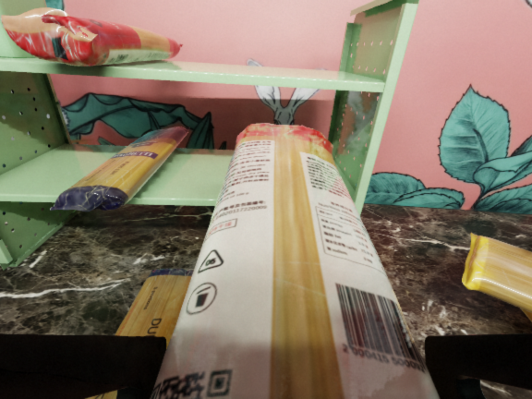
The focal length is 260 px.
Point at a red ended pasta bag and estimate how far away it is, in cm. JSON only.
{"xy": [101, 39], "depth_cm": 23.4}
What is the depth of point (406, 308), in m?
0.364
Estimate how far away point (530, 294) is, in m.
0.253
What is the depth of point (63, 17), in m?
0.215
